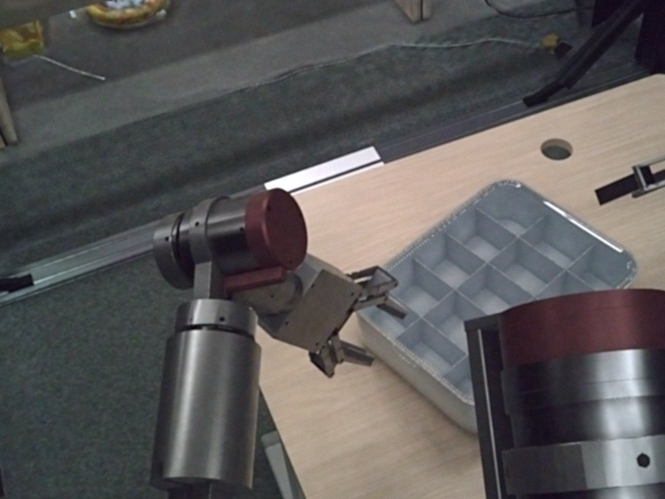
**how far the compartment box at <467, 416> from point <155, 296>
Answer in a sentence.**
distance from the compartment box at <467, 416> to point <155, 296> is roughly 1.13 metres

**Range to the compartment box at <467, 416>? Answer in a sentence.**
The distance from the camera to the compartment box at <467, 416> is 1.11 metres.

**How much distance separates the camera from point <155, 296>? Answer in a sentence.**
Measured from the camera, point <155, 296> is 2.10 metres away.

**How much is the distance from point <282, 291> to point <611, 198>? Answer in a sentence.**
A string stretched from point <282, 291> to point <611, 198> would measure 0.49 metres.

